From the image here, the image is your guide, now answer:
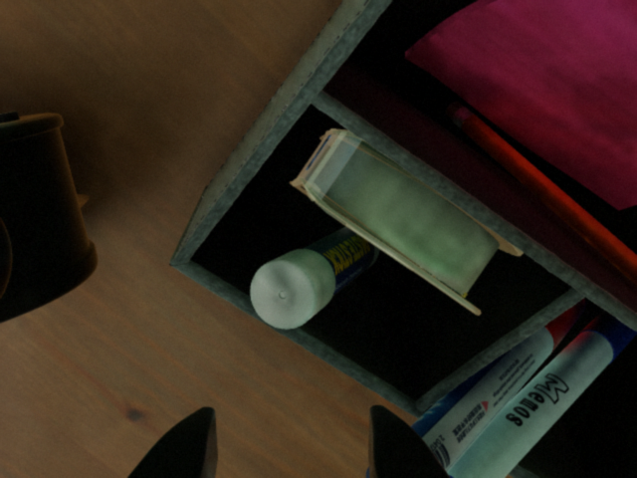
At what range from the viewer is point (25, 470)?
1.109 feet

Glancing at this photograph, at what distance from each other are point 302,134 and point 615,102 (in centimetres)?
11.2

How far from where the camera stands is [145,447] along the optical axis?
33.3cm

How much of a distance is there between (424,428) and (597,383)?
0.406 feet

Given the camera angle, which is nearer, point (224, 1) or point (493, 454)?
point (493, 454)

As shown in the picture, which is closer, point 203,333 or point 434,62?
point 434,62

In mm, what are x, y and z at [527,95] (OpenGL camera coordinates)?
(66, 46, -237)

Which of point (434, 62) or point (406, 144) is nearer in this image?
point (406, 144)

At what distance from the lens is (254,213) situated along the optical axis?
0.935 feet

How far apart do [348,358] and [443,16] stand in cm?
12.3

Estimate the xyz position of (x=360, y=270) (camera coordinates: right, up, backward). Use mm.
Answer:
(15, -11, -262)

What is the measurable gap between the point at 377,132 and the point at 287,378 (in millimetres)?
170

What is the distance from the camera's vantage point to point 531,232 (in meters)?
0.195

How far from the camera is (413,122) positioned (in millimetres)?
230

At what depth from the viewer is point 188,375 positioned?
0.319m

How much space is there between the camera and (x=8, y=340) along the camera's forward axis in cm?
31.3

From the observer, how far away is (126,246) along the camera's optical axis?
0.297 meters

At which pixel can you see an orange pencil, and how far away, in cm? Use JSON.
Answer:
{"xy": [500, 153], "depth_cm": 25.6}
